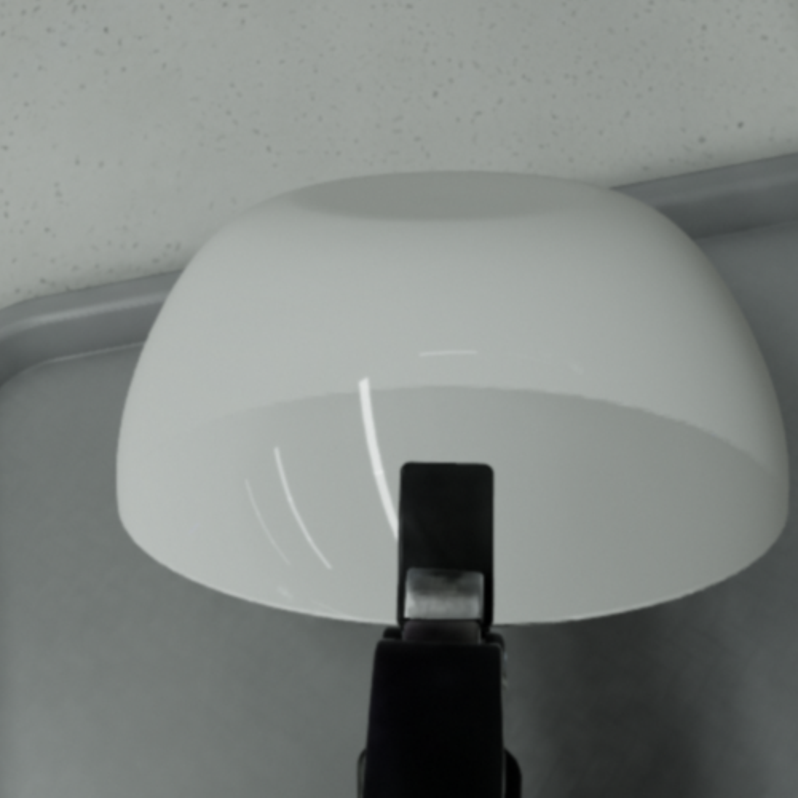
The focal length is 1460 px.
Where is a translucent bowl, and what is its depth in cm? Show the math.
Pixel: (216, 463)
Opposite edges: (126, 399), (777, 399)
Size in pixels = 777 - 126 = 651 px
Actual size ≈ 17.5 cm
Distance from the camera = focal length × actual size / size in pixels = 1460 × 17.5 / 651 = 39.2 cm
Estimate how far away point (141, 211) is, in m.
0.591
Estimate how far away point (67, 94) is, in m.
0.620
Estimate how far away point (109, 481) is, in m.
0.537
